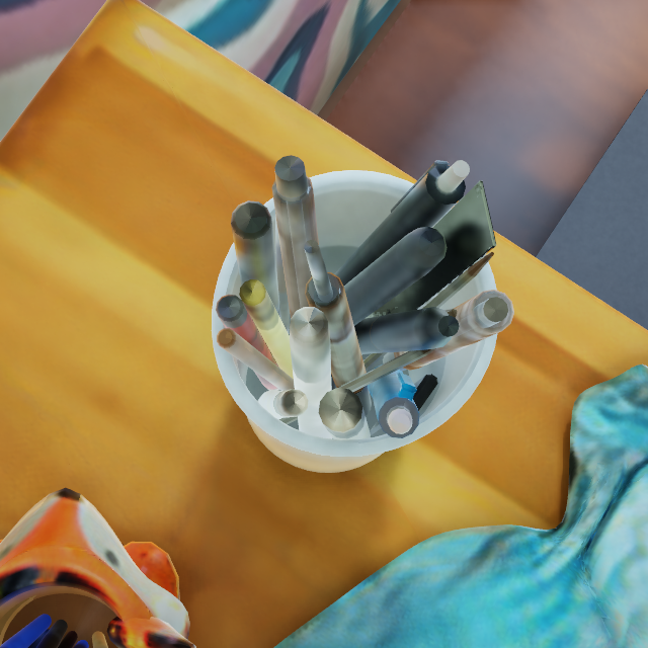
Input: Guess how far point 65,590 is from the lens.
Output: Point 65,590 is at a depth of 477 millimetres.
Input: Checking: how far is the dark grey pen at 374,279 from the beige stick at 284,382?
Output: The straight-line distance between the dark grey pen at 374,279 and the beige stick at 284,382 is 65 millimetres.
Input: From this vantage point, how far off is point 383,322?
Output: Along the camera's viewing axis, point 383,322 is 438 millimetres out.
Input: For my depth test, please say which of point 602,482 and the dark grey pen at 374,279 is the farther object.
Output: Measured from the camera, the farther of point 602,482 and the dark grey pen at 374,279 is point 602,482.
Input: Range to point 366,214?
Output: Point 366,214 has a depth from the camera of 454 millimetres.
